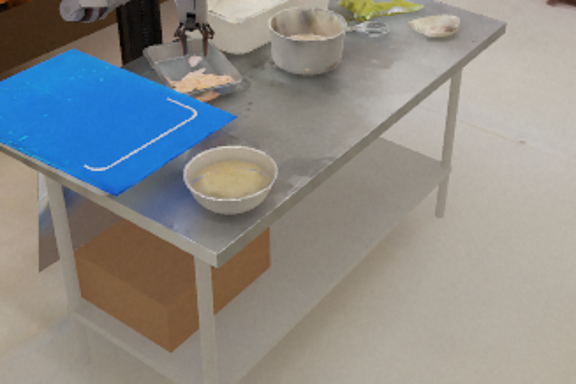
- Quick one: is the metal bowl @ (245, 177) under 1 ft wide? Yes or no?
- Yes.
- Can you tell how far the blue board @ (80, 110) is from the camera?
- Roughly 6.8 ft.
- Which is nearer to us in this shot, the metal bowl @ (245, 177) or the grey metal tray @ (159, 55)?
- The metal bowl.
